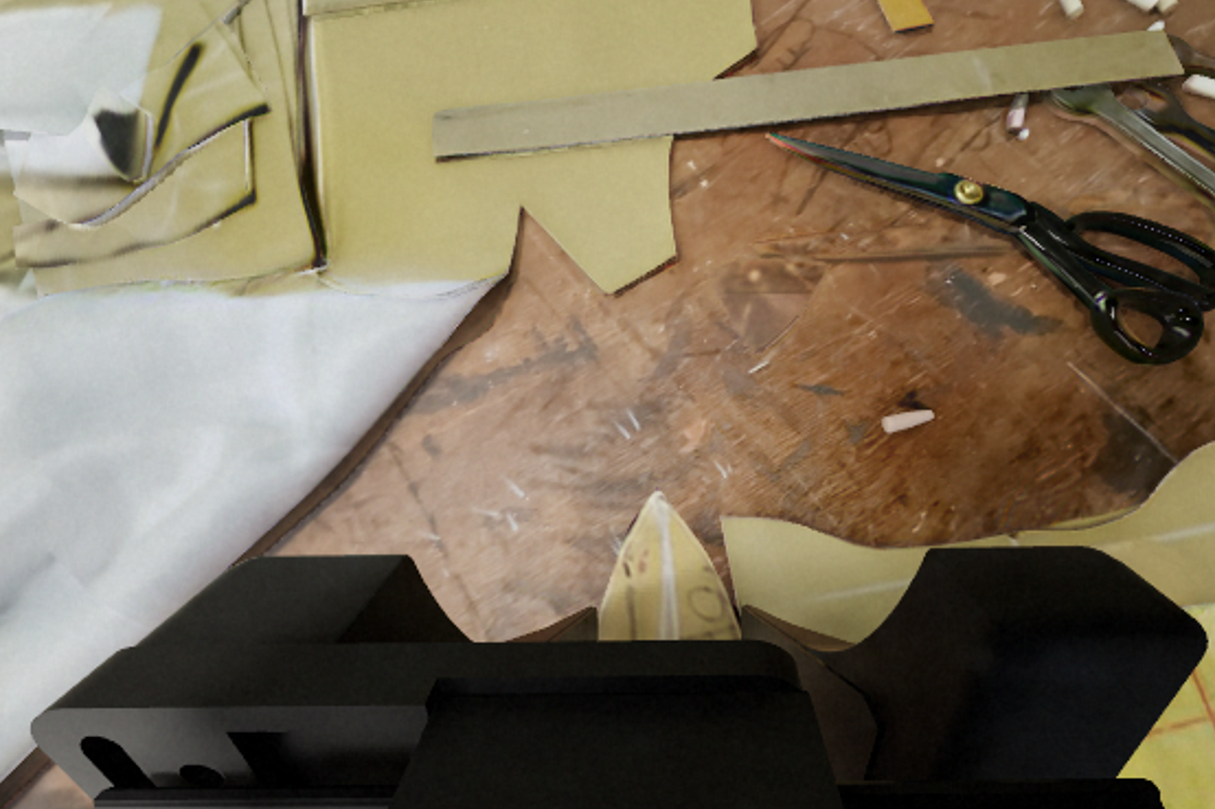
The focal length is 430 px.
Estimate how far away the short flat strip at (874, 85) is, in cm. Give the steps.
Real size ≈ 47.7 cm
Edges: (432, 136), (1175, 52)
Size in the image = √((1175 − 432)² + (136 − 52)²) = 748 px
Distance from the camera = focal length × real size ÷ size in the image = 430 × 47.7 ÷ 748 = 27.4 cm
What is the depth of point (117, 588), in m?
0.198
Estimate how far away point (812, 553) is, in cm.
21.4
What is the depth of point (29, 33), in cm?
28.0
